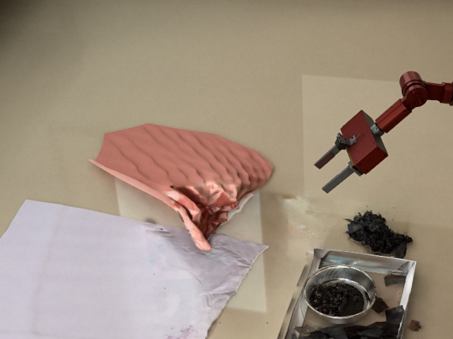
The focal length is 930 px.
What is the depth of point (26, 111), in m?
3.630
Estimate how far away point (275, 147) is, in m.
3.300
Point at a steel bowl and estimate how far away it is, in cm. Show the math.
Location: (344, 274)
Endpoints: (302, 294), (377, 294)
Apparent span = 377 - 302 = 75 px
Real span ≈ 21.2 cm
Depth = focal length · real span / apparent span = 930 · 21.2 / 75 = 262.9 cm
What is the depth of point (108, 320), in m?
2.713
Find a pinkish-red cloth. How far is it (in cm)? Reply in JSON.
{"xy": [175, 156], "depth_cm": 319.9}
